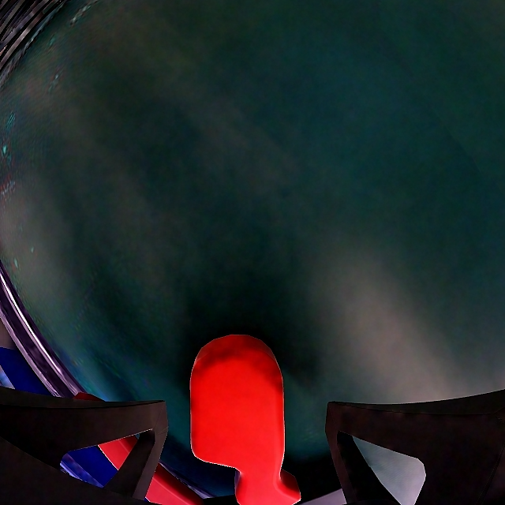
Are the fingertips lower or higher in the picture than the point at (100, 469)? Higher.
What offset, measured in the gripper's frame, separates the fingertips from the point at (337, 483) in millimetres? 45 mm to the right; 51 mm down; 9 mm forward.
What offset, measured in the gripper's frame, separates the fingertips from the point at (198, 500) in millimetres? 26 mm to the left; 65 mm down; 12 mm forward.
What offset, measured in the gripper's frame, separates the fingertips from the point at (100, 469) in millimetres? 107 mm to the left; 87 mm down; 40 mm forward.
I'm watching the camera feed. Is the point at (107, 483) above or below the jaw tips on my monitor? Below.
